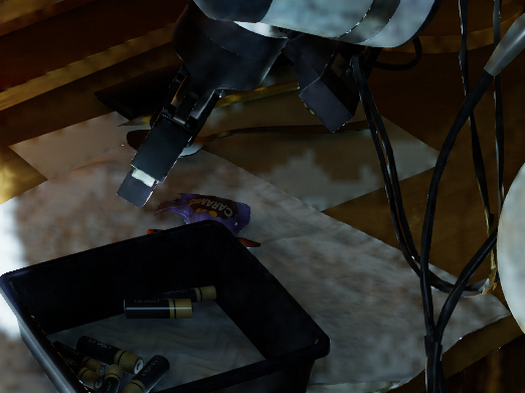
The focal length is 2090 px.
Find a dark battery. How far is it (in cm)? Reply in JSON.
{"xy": [181, 305], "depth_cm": 145.2}
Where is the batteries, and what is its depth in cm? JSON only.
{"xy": [159, 362], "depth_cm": 139.4}
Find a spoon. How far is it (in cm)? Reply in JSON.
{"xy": [189, 151], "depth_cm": 165.6}
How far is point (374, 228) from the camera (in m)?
1.574
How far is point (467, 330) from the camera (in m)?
1.453
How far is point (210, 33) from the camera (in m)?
1.443
